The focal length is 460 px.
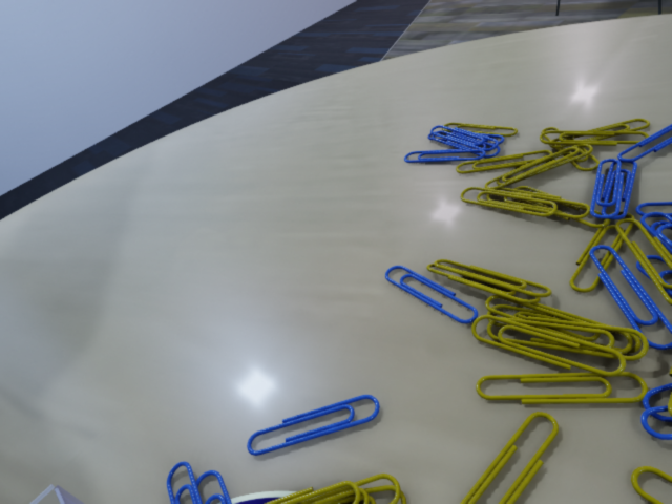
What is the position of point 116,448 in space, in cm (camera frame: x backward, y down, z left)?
(-18.7, 8.0, 8.9)

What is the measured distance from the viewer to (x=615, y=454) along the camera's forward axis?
0.430ft

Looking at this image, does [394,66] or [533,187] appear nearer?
[533,187]

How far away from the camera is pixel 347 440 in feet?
0.52

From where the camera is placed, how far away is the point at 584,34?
0.35 metres

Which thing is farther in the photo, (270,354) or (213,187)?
(213,187)

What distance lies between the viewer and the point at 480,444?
0.14 meters

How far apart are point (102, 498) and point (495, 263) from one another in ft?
0.59

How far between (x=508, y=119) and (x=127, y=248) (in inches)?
10.36

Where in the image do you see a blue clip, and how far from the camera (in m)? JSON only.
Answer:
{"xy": [450, 138], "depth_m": 0.283}

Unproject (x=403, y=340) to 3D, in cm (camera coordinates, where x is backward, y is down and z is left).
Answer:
(-18.4, 3.5, -2.7)

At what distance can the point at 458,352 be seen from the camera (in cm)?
17.2

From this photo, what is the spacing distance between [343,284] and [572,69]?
228 mm

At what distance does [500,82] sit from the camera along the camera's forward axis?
331mm

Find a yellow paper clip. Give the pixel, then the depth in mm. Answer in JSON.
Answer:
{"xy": [524, 174], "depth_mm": 231}

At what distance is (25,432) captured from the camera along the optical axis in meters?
0.21

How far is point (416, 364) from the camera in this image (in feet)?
0.57

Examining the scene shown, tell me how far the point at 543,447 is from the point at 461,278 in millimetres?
73

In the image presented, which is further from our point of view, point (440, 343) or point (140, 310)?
point (140, 310)
